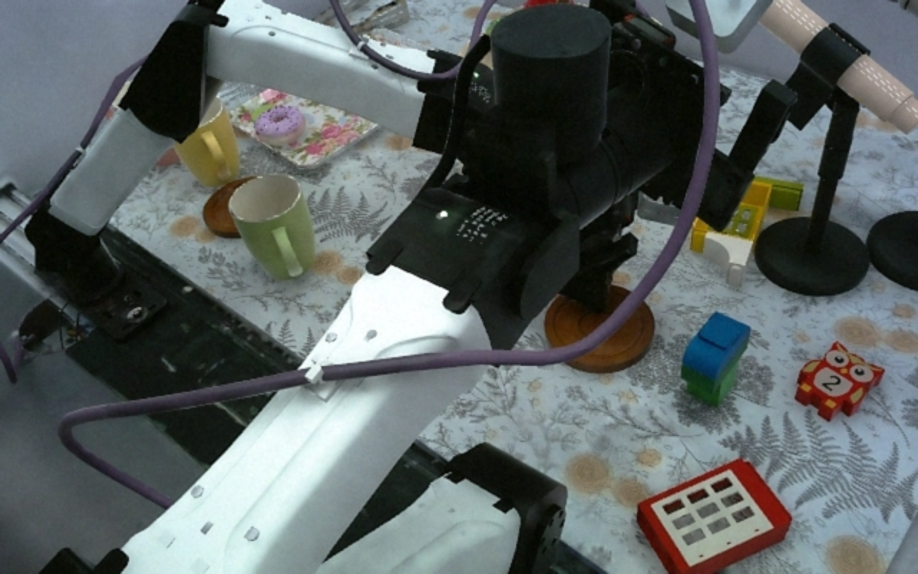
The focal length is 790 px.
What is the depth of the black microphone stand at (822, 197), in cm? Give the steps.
Real size ~ 25.4 cm
Opposite edges: (804, 295), (853, 37)
Size in the image = sqrt((853 - 804)**2 + (295 - 37)**2) = 263 px
Distance = focal length * real size / size in the image = 790 * 25.4 / 263 = 76.3 cm
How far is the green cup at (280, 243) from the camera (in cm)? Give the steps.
Real size ~ 12.1 cm
Opposite edges: (258, 177), (292, 279)
Size in the image = sqrt((292 - 258)**2 + (279 - 177)**2) = 108 px
Distance = focal length * real size / size in the image = 790 * 12.1 / 108 = 88.5 cm
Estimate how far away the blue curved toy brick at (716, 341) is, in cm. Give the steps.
Real size ~ 5.9 cm
Opposite edges: (695, 370), (734, 319)
Size in the image = sqrt((734 - 695)**2 + (370 - 319)**2) = 64 px
Distance = focal length * real size / size in the image = 790 * 5.9 / 64 = 72.8 cm
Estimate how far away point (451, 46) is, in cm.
124.3
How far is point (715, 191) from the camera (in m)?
0.49
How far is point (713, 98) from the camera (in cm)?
32.8
